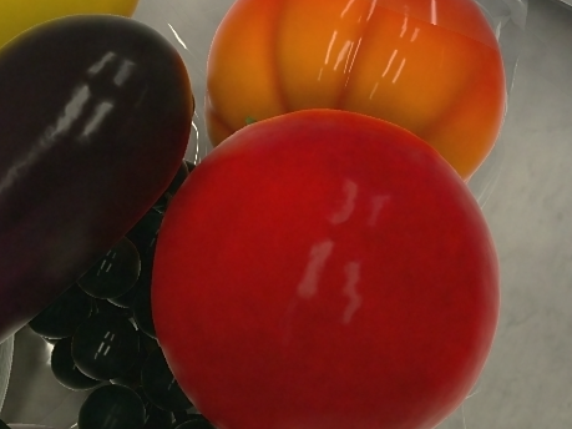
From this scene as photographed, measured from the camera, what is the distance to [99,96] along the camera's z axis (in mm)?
165

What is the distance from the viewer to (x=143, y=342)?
0.236 metres

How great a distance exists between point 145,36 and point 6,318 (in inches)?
2.46

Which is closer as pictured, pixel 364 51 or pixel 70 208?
pixel 70 208

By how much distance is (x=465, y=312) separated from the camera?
0.567 feet

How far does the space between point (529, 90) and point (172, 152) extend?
16.0 cm

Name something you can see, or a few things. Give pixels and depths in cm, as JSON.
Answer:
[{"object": "red fake food", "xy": [266, 272], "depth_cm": 16.4}, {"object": "dark purple fake food", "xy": [38, 197], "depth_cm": 16.6}]

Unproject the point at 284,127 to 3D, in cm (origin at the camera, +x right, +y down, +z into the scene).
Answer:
(0.0, -1.7, 18.2)

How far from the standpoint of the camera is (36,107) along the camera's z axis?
0.540ft

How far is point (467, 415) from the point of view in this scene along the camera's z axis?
26.6cm

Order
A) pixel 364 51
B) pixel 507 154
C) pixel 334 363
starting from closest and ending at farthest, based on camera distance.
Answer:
1. pixel 334 363
2. pixel 364 51
3. pixel 507 154

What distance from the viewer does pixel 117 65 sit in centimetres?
16.8

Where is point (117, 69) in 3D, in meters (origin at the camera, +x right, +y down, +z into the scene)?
(-0.031, -0.027, 0.168)

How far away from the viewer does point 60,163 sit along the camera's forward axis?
166 millimetres

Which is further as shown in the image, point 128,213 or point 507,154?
point 507,154

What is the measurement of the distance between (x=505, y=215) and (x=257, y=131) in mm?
127

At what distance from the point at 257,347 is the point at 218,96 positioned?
0.276 feet

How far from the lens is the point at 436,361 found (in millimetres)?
170
